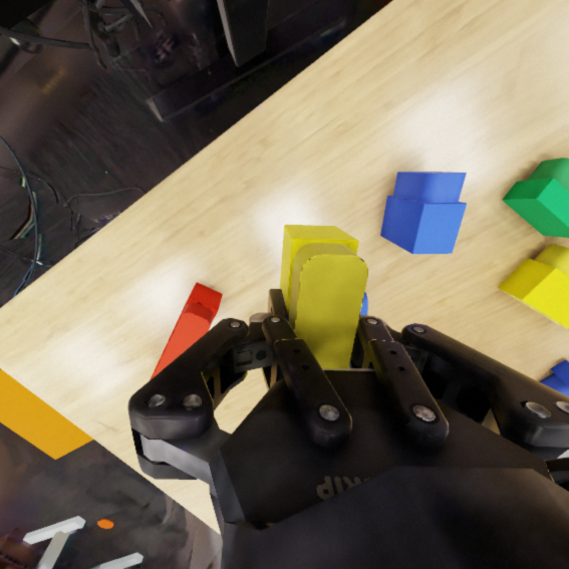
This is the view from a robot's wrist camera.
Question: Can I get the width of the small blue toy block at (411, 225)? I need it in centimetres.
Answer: Approximately 6.6 centimetres.

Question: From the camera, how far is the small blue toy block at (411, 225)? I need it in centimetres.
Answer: Approximately 21.5 centimetres.

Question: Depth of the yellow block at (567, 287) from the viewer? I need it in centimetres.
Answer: Approximately 26.0 centimetres.

